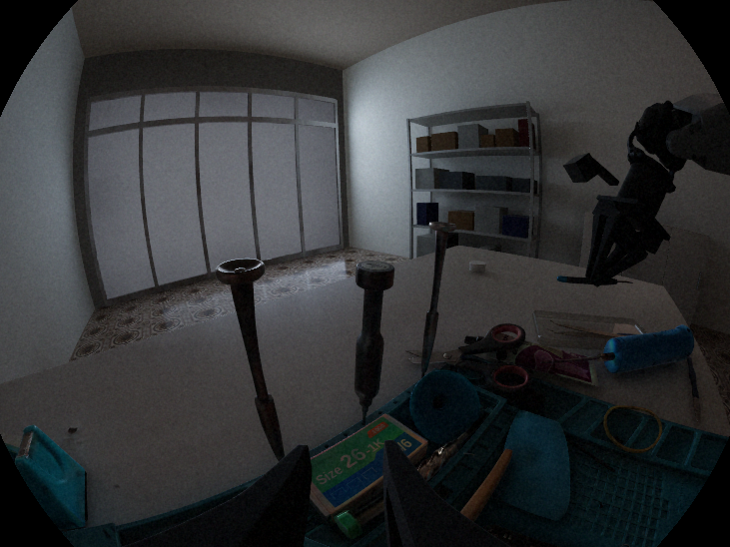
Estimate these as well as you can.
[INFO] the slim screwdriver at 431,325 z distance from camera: 18.0 centimeters.
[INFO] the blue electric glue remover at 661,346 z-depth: 14.7 centimeters.
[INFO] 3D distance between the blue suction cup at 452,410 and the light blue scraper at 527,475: 7.1 centimeters.
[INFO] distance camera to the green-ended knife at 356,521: 8.9 centimeters.
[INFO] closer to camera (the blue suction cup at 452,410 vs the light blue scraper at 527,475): The light blue scraper.
